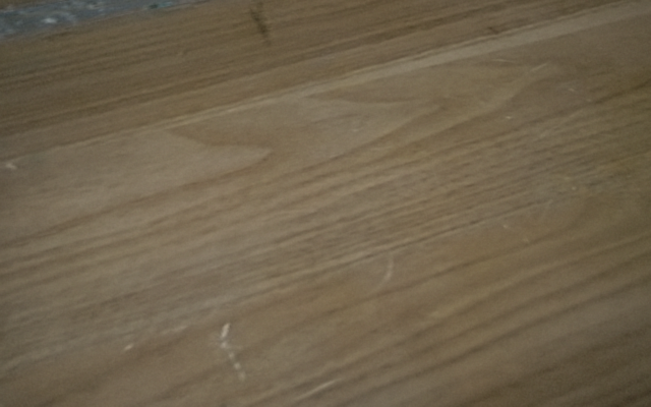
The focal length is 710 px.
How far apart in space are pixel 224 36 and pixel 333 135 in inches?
2.79

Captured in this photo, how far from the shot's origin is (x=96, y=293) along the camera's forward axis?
228mm

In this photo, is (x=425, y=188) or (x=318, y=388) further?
(x=425, y=188)

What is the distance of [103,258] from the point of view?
236 mm

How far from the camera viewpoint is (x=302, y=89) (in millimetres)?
286

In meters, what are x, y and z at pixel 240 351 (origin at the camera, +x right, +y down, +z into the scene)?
(-0.026, 0.046, 0.219)

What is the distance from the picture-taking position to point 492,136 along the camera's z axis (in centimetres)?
27.7

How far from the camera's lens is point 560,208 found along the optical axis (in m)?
0.259

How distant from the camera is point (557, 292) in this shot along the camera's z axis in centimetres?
23.8

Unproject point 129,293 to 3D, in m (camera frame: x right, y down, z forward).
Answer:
(-0.063, 0.029, 0.229)

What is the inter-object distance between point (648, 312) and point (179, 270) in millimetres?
157

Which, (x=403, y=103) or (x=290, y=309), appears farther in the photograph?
(x=403, y=103)

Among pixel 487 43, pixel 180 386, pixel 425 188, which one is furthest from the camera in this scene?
pixel 487 43

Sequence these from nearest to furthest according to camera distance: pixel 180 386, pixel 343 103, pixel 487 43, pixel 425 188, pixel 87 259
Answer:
pixel 180 386 < pixel 87 259 < pixel 425 188 < pixel 343 103 < pixel 487 43

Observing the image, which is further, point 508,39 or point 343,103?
point 508,39

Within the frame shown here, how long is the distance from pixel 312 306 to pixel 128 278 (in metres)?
0.061

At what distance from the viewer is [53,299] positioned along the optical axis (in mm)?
226

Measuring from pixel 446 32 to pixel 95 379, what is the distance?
0.665 ft

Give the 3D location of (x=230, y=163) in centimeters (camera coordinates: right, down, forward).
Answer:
(-3.5, -1.5, 26.2)

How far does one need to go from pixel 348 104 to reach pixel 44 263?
0.420 feet

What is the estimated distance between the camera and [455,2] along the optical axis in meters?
0.323

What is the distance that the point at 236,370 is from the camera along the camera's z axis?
0.216 m

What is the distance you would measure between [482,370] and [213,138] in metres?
0.129
